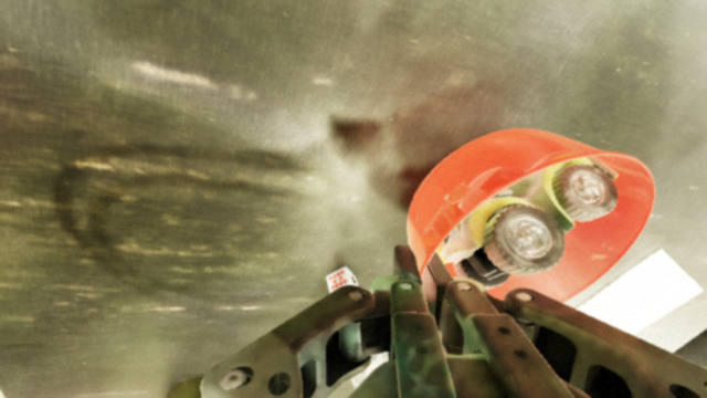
- approach-axis distance from the gripper tips to the white paper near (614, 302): 176 millimeters
- end effector centering move for the white paper: Right: 248 millimeters / down: 129 millimeters
